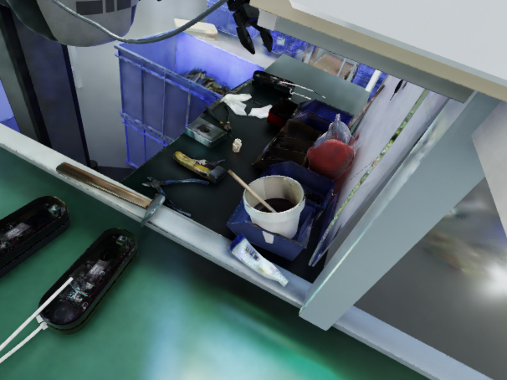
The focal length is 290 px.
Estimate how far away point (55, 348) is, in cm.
45.1
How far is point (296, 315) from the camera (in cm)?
57.3
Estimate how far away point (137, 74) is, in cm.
133.4
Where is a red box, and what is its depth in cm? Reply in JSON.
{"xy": [279, 121], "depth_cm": 102.7}
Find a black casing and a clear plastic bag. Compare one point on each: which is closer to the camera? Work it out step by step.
Black casing: at (84, 279), depth ≈ 50.0 cm
Clear plastic bag: at (338, 132), depth ≈ 76.6 cm
Comparison: 50.0 < 76.6
Closer to the camera: black casing
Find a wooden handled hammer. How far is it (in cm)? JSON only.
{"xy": [108, 186], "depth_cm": 65.3}
